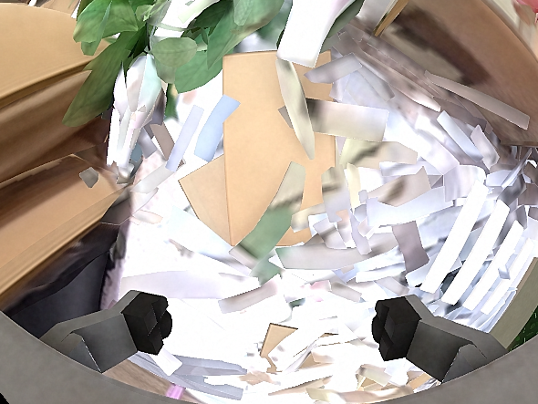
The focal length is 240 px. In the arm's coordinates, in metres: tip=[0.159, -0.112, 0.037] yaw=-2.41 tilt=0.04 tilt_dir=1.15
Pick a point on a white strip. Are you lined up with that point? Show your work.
White strip: pixel (498, 258)
Spot straight below the gripper: (280, 239)
Gap right in the picture ≈ 0.167 m
Gap up in the picture ≈ -0.018 m
Picture right, in the arm's axes = (cos(yaw), sin(yaw)) = (cos(-2.41), sin(-2.41)) = (-0.744, -0.668)
Picture up, in the arm's axes = (-sin(yaw), cos(yaw)) = (0.668, -0.744)
Move = gap right · picture right + gap up · picture up = 0.167 · (-0.744, -0.668) + (-0.018) · (0.668, -0.744) = (-0.136, -0.098) m
New position = tip + move = (0.159, -0.112) + (-0.136, -0.098) = (0.023, -0.210) m
Distance to move = √((-0.136)² + (-0.098)²) = 0.168 m
Lined up (within 0.02 m)? 0.168 ≥ 0.02, so no
